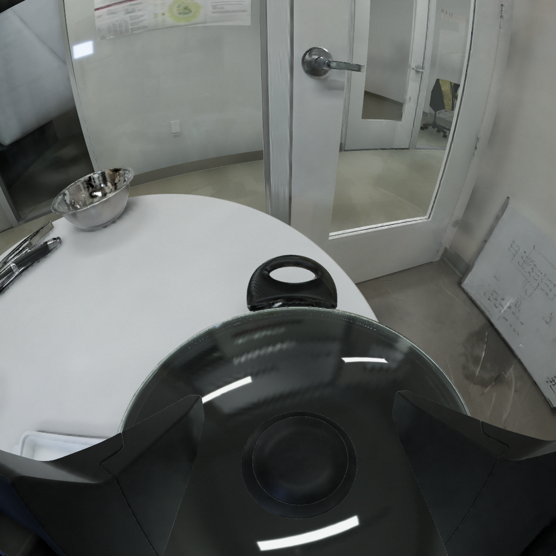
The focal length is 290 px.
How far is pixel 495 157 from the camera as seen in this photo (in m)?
0.992

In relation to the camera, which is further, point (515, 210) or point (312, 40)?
point (515, 210)

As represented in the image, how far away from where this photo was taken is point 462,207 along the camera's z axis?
126.1 centimetres

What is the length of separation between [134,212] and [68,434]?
464 millimetres

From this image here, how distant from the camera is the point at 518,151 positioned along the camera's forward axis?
855mm

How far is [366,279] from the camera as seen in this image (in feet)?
4.569

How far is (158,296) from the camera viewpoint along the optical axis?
0.389m

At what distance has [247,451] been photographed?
5.14 inches

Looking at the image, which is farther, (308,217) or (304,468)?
(308,217)

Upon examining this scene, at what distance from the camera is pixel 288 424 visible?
12.2 centimetres

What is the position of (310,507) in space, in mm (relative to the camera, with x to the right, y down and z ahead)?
(16, 112, 107)

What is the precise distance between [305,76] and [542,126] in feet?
3.300

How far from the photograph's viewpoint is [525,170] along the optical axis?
0.854m

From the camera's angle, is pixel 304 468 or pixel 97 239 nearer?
pixel 304 468

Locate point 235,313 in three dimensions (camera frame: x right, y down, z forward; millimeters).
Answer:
(-56, 46, 370)

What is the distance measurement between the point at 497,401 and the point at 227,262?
1.247 m

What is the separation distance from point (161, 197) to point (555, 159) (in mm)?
1413
